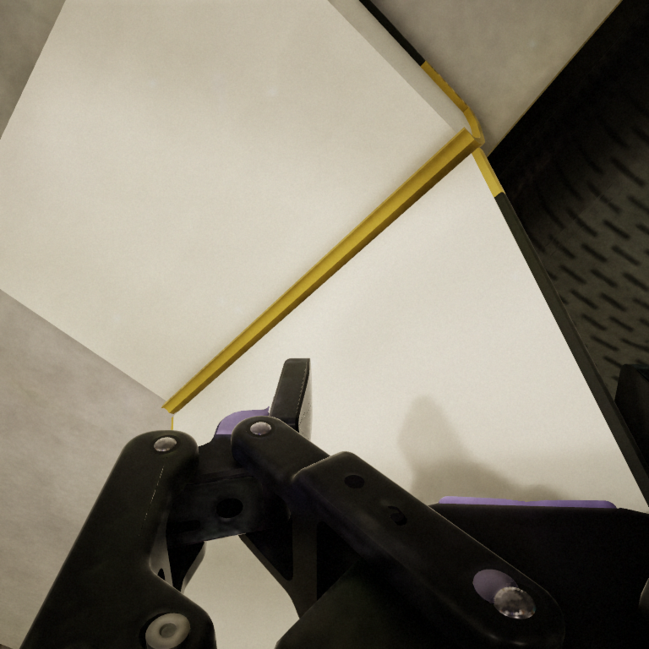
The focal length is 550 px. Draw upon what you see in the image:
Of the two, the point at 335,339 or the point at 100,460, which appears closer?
the point at 335,339

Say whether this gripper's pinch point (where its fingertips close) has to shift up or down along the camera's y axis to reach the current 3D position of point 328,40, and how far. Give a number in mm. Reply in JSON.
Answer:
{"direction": "up", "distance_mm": 122}

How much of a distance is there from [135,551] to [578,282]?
12.99 inches

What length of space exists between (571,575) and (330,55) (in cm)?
19.5

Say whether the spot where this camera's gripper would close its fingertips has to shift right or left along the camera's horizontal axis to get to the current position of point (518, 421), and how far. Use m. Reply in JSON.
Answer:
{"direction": "right", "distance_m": 0.018}

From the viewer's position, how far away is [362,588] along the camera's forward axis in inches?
3.02

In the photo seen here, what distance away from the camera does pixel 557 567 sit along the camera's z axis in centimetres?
8.0

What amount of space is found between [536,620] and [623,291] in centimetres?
32.0

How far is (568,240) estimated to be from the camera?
0.338 meters

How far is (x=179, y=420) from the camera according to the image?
0.337 metres

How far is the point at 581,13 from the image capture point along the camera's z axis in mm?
228

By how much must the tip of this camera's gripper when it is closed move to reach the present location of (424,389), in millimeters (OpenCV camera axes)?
(-4, 9, 28)

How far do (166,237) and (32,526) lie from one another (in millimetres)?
439

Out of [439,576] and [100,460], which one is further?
[100,460]

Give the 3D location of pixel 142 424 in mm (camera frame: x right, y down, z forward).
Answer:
(-143, 79, 434)

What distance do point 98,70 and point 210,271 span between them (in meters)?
0.101

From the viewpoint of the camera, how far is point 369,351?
0.226 m

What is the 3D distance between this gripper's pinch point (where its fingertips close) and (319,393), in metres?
0.085

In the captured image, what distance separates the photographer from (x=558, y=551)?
83 millimetres

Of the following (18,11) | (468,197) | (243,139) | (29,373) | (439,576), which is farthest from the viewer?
(29,373)

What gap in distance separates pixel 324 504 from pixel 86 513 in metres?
0.520

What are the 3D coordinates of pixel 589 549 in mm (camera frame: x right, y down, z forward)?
(40, 34, 84)

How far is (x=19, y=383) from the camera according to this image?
1.406ft

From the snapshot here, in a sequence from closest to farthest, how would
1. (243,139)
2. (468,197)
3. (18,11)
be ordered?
1. (468,197)
2. (243,139)
3. (18,11)

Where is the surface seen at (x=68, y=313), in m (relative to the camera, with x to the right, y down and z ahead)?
(-0.146, -0.007, 0.315)

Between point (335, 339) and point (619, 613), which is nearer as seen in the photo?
point (619, 613)

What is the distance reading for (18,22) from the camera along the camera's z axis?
26.6 centimetres
